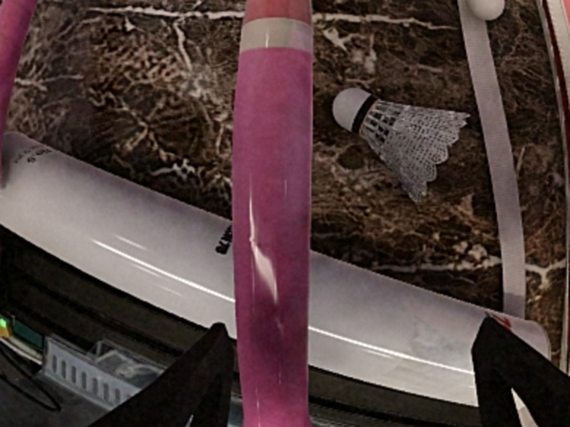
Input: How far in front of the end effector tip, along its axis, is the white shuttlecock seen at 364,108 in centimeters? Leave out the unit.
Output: 14.5
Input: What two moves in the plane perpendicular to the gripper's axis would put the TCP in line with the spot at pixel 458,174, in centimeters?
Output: right by 8.0, then down by 1.9
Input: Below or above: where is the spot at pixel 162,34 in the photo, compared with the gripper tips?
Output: above
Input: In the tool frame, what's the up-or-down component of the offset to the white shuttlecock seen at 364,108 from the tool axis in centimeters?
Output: up by 2.8
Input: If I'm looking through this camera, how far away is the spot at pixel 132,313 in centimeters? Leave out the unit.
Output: 25.0
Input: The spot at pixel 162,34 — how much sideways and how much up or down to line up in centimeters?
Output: left by 12.7, then up by 7.6
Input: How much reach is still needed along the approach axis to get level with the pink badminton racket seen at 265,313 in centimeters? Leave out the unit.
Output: 1.4
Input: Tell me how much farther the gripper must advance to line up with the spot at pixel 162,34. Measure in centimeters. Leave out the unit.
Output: 19.4
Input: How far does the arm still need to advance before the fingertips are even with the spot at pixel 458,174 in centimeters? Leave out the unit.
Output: 15.6
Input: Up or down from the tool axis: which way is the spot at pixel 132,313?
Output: down
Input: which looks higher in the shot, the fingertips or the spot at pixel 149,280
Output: the spot at pixel 149,280
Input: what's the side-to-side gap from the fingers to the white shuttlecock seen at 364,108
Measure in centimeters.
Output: right by 1.3
